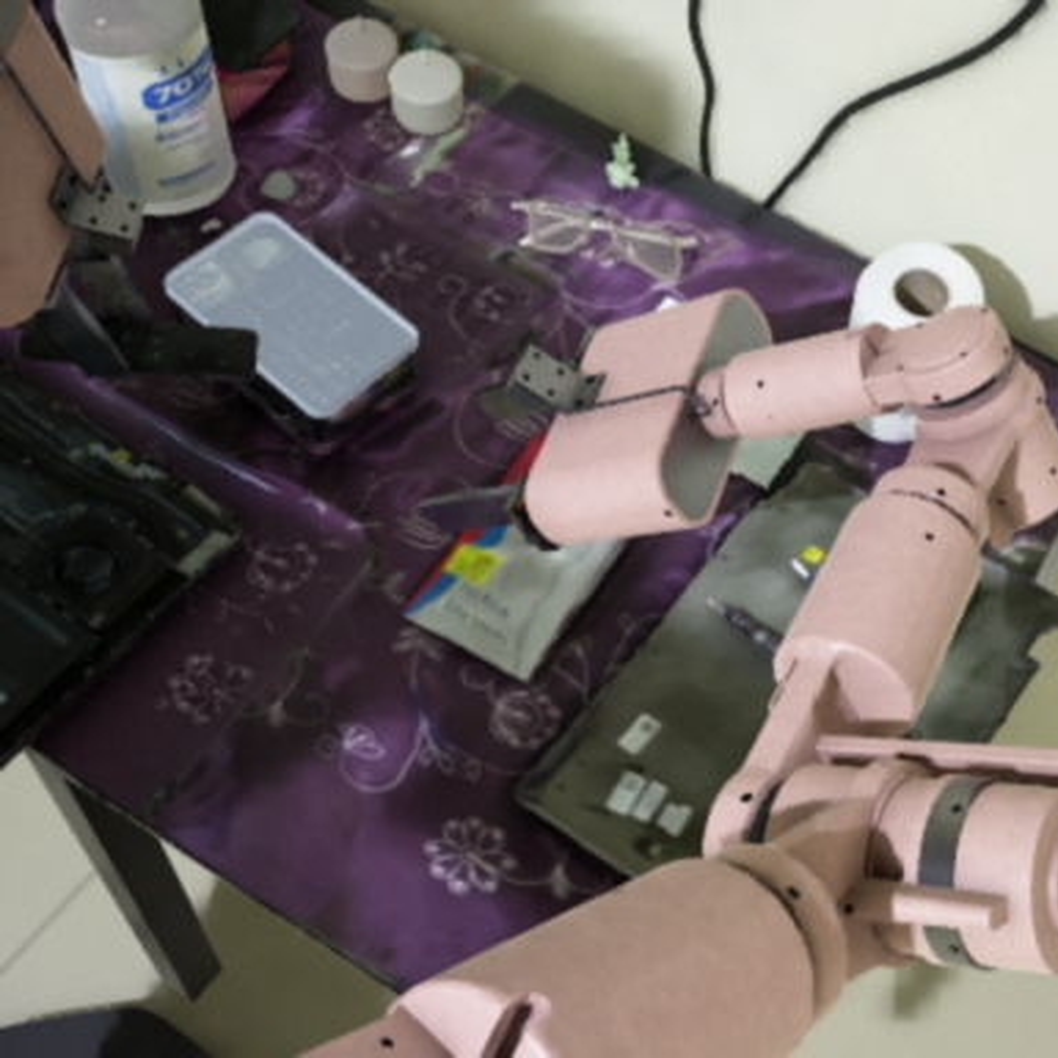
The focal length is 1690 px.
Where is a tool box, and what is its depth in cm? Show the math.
Location: (243, 276)
Endpoints: (240, 389), (344, 270)
Size in pixels = sqrt((344 - 240)^2 + (389 - 270)^2) = 158 px
True size ≈ 10.6 cm
Depth = focal length * true size / size in pixels = 1690 * 10.6 / 158 = 113.4 cm
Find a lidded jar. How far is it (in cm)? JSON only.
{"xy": [378, 86], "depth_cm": 128.2}
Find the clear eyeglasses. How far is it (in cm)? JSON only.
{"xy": [546, 216], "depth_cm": 122.8}
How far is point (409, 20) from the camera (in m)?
1.387
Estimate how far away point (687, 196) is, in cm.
127.4
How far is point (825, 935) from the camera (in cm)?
54.0
